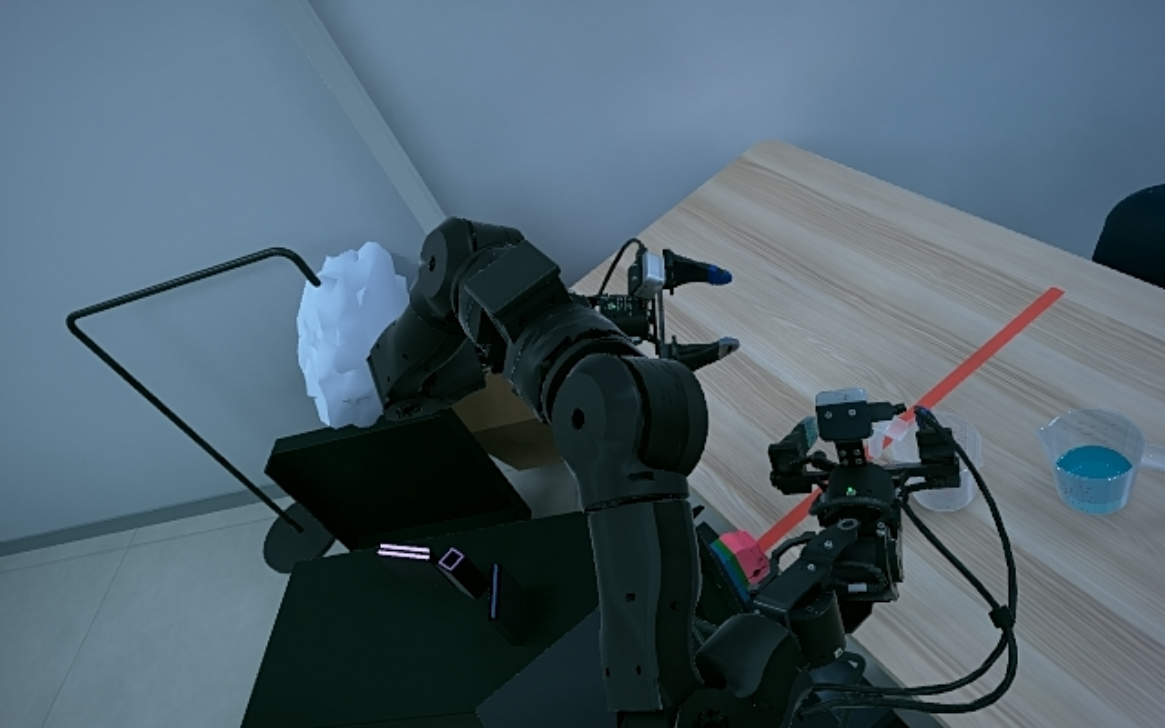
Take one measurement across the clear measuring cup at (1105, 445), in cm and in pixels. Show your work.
True span ≈ 10.5 cm
Opposite edges: (1056, 489), (1133, 421)
Span in pixels = sqrt((1133 - 1056)^2 + (489 - 421)^2) = 103 px
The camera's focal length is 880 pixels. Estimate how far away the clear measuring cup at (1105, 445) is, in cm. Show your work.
Distance from the camera = focal length * true span / span in pixels = 880 * 10.5 / 103 = 89.7 cm
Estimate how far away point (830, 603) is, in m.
0.651
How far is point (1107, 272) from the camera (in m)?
1.161
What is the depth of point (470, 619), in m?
1.985
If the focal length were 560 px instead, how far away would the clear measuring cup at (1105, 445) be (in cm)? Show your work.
Distance from the camera = focal length * true span / span in pixels = 560 * 10.5 / 103 = 57.1 cm
